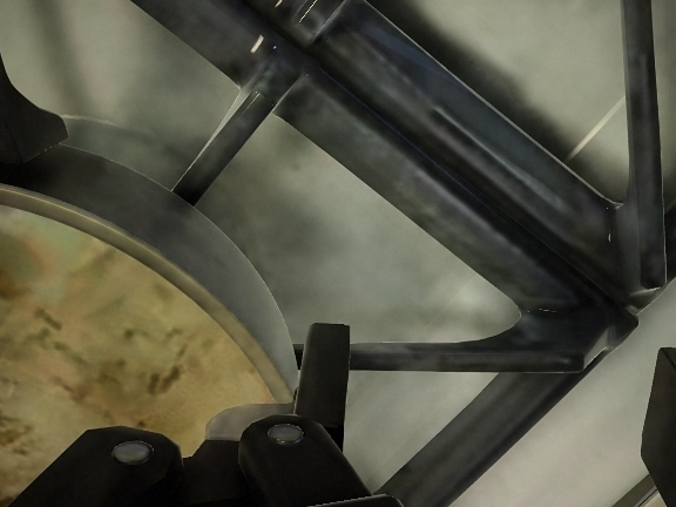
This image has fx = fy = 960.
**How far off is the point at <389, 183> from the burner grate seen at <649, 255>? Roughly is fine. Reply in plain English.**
I'd say 7 cm.

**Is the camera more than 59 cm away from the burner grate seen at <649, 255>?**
no

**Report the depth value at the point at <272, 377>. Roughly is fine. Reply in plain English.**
I'd estimate 21 cm.

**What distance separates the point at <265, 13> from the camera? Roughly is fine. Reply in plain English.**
It's 26 cm away.

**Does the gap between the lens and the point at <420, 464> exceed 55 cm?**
no

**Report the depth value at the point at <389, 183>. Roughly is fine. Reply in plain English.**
That's 27 cm.

